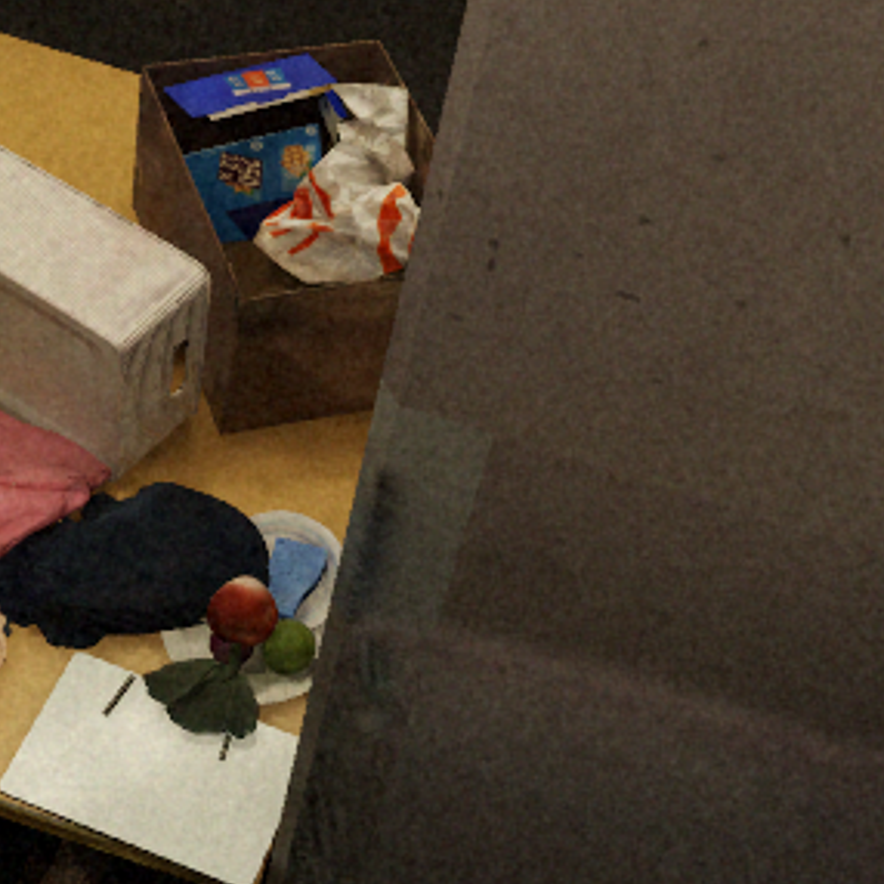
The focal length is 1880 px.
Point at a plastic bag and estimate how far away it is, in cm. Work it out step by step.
Location: (347, 233)
Edges: (312, 284), (407, 102)
Span in the image = √((407 − 312)² + (284 − 102)²) = 205 px
Physical span ≈ 28.4 cm
Distance from the camera = focal length × physical span / span in the image = 1880 × 28.4 / 205 = 260.4 cm
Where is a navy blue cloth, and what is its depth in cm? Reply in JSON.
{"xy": [180, 542], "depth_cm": 227.4}
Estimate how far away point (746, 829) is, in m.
1.753
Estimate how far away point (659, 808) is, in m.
1.766
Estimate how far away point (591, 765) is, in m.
1.750
